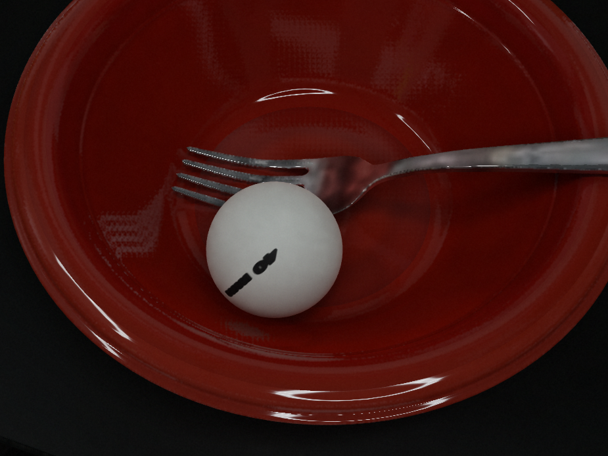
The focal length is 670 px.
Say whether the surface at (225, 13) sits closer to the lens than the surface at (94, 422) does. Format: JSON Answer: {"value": false}
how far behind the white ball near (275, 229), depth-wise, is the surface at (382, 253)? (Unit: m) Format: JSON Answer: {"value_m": 0.043}
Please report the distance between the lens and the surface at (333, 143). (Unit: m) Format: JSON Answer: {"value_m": 0.241}
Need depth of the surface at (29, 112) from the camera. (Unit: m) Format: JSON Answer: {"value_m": 0.182}
